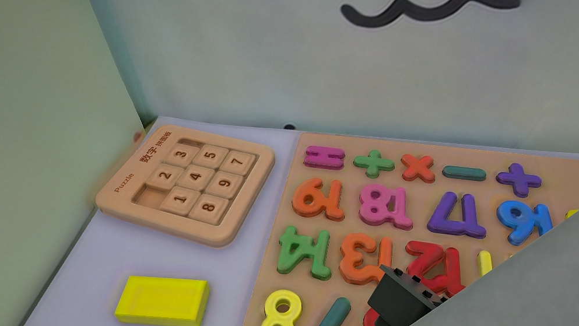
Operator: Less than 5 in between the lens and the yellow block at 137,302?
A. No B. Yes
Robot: A.
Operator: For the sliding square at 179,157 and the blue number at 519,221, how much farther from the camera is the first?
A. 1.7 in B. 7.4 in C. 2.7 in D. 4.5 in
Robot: C.
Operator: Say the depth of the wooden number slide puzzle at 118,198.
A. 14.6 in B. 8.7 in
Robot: A.
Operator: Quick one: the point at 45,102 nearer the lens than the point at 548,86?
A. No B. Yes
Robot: B.
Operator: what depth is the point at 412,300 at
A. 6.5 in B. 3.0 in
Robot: A.
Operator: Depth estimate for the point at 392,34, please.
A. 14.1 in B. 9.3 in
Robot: A.
